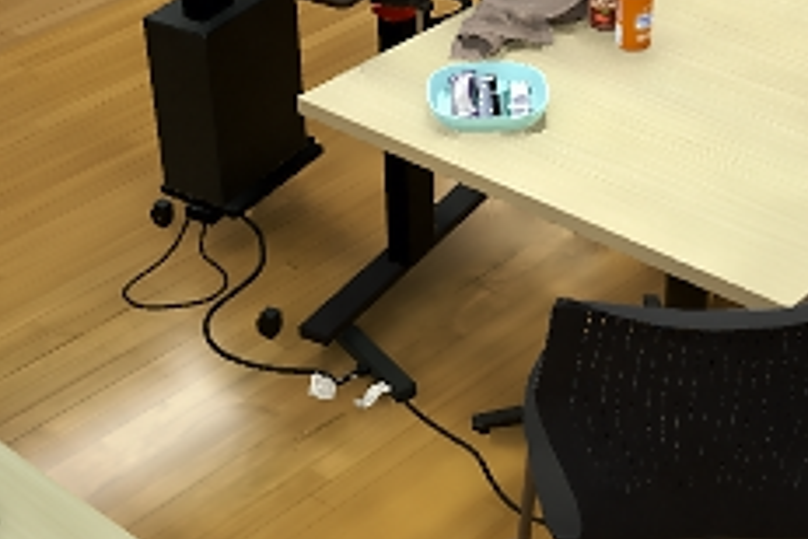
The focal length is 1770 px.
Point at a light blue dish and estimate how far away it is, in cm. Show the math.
Location: (505, 75)
Edge pixels: (427, 98), (548, 98)
Size in pixels = 548 - 427 = 121 px
Real size: about 18.7 cm
Depth = focal length * real size / size in pixels = 1770 * 18.7 / 121 = 273.5 cm
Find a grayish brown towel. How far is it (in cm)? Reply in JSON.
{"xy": [491, 22], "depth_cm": 290.5}
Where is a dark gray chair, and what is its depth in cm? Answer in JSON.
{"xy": [648, 470], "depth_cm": 225.5}
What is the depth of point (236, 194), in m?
3.637
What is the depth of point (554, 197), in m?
2.513
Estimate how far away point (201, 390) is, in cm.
333.1
